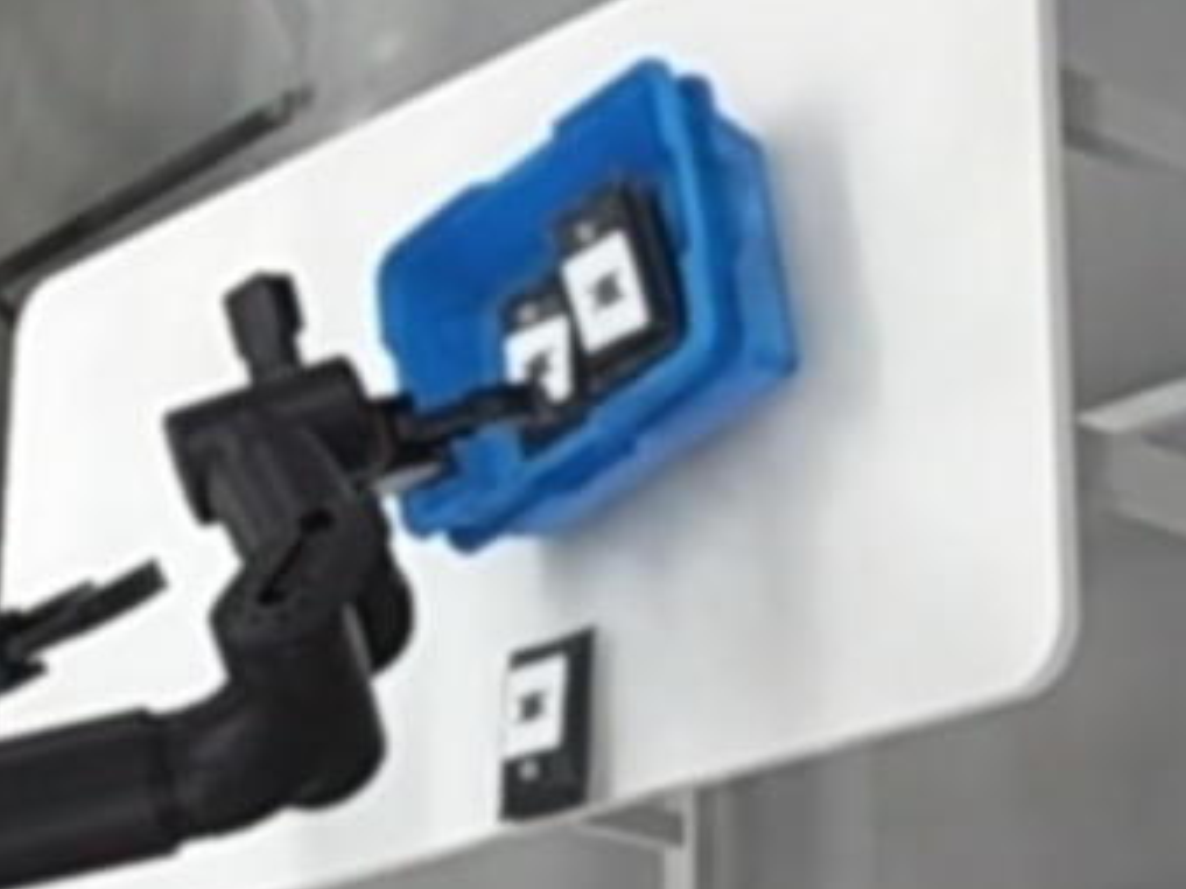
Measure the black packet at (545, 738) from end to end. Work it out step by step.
Actual span ≈ 12.8 cm
Endpoints: (545, 641), (545, 818)
Span in pixels = 818 − 641 = 177 px
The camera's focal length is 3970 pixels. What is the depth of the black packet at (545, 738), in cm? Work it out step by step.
Distance = focal length × actual span ÷ span in pixels = 3970 × 12.8 ÷ 177 = 287.1 cm
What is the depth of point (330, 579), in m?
2.143
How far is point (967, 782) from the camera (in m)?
3.474
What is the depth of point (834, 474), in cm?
259.2
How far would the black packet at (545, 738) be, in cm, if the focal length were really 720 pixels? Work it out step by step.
Distance = focal length × actual span ÷ span in pixels = 720 × 12.8 ÷ 177 = 52.1 cm
